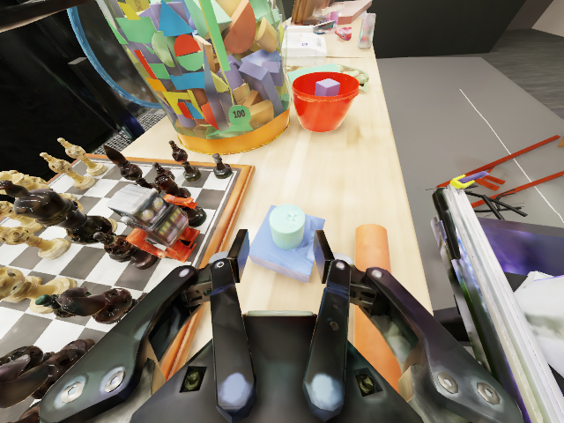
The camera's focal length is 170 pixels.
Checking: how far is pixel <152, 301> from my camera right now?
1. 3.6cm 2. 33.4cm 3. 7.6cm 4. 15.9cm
3
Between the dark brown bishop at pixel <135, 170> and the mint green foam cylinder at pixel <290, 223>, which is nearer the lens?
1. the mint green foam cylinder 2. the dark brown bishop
1
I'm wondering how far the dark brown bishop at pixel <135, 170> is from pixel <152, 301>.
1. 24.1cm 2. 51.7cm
1
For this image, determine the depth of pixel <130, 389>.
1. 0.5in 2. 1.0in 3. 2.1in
3
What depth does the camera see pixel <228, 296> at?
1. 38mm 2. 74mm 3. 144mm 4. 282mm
2
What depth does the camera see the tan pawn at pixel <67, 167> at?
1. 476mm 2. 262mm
2
